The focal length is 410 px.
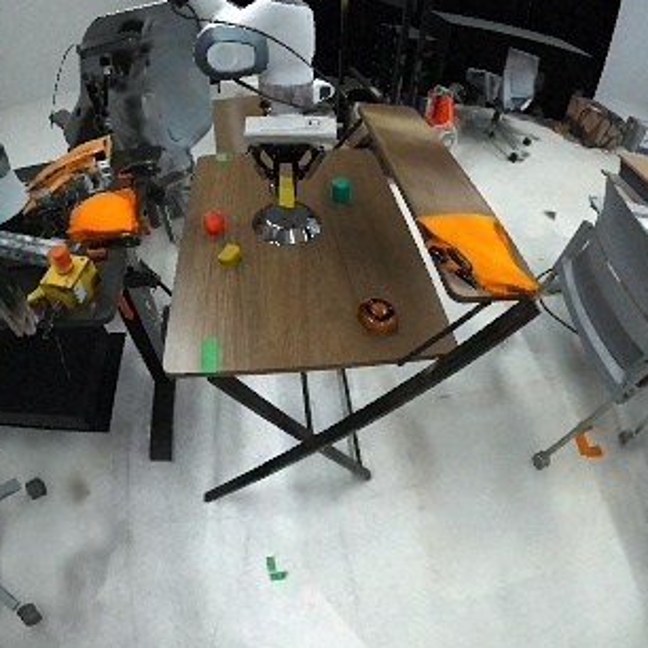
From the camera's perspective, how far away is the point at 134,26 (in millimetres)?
819

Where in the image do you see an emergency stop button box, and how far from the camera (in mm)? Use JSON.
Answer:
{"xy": [68, 270], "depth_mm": 571}

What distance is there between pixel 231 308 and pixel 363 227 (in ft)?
1.026

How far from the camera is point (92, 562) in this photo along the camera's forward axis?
36.03 inches

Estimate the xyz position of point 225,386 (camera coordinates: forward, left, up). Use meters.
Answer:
(0.602, 0.148, -0.097)

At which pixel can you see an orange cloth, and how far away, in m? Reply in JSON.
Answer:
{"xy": [475, 250], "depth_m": 0.523}

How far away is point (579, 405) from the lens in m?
1.346

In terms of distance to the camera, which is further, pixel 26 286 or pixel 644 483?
pixel 644 483

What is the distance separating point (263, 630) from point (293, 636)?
80 millimetres

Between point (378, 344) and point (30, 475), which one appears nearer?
point (378, 344)

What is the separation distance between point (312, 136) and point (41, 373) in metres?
1.104

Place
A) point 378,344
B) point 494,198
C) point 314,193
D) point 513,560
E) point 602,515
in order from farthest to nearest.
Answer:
1. point 494,198
2. point 602,515
3. point 513,560
4. point 314,193
5. point 378,344

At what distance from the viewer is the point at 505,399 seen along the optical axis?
1360 millimetres

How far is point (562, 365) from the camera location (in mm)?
1458

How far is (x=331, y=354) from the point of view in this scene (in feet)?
1.952

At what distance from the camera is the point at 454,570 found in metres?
1.000

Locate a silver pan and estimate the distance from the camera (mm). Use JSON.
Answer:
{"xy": [282, 221], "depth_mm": 739}

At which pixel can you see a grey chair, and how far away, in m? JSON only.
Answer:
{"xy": [608, 314], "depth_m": 0.919}

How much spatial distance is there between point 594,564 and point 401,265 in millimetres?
1207

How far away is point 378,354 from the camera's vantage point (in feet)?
1.968

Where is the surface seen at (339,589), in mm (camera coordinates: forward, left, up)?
(962, -58, -735)
